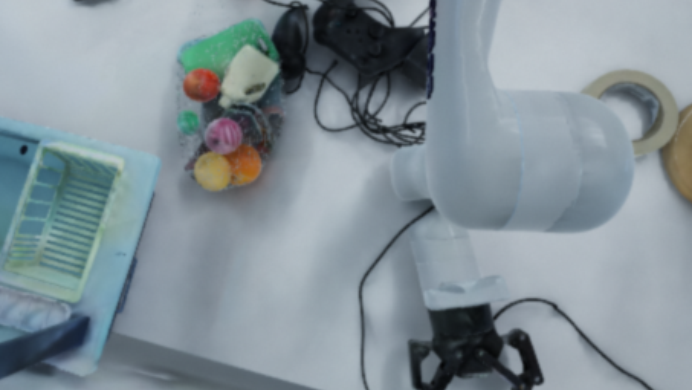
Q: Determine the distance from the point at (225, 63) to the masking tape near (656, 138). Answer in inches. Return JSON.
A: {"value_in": 22.5}
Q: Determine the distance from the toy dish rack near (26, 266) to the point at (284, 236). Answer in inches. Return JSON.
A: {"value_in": 13.8}
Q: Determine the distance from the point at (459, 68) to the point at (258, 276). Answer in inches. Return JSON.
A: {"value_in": 17.6}
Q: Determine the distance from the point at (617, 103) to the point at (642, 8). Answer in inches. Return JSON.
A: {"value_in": 5.7}
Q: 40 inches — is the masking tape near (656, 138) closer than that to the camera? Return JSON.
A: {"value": true}
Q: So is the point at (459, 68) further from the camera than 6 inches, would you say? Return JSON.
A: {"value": true}
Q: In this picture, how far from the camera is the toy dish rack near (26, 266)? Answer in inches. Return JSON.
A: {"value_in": 22.5}
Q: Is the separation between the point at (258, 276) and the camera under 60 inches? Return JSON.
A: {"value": true}
